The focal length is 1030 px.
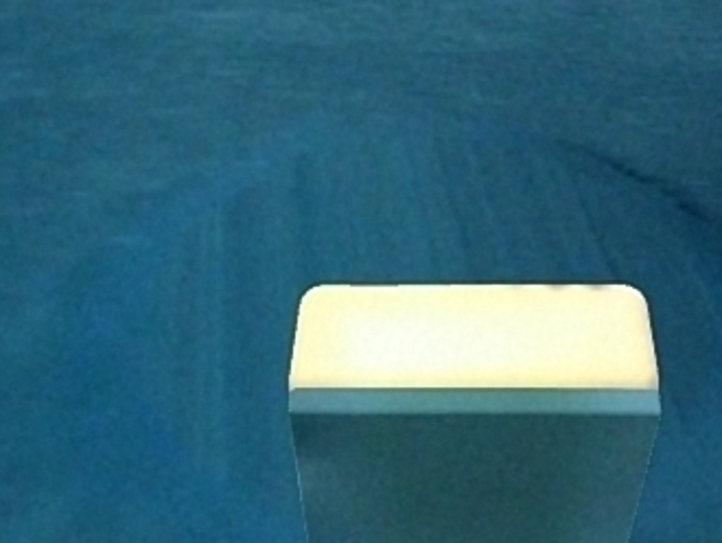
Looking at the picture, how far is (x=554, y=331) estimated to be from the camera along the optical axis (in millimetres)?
190

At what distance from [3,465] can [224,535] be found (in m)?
0.073

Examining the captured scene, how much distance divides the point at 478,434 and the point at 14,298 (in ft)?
0.765

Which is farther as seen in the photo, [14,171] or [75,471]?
[14,171]

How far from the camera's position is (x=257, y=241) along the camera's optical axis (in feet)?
1.270

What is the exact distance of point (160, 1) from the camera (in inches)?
21.03

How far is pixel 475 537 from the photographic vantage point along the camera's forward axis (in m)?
0.206

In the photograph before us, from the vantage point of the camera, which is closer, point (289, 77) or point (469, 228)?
point (469, 228)

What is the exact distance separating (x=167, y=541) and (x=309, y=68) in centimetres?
25.6

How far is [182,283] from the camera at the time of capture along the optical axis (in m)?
0.371

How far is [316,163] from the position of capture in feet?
1.391

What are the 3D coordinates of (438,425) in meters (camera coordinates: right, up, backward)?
(0.014, -0.028, -0.182)

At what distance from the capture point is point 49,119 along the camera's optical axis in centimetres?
45.5

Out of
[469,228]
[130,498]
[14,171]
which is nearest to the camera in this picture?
[130,498]

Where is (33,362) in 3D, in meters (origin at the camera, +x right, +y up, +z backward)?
(-0.105, -0.030, -0.345)

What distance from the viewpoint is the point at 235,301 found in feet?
1.191

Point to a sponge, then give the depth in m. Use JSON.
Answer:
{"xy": [399, 421], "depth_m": 0.182}

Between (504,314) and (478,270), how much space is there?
176 mm
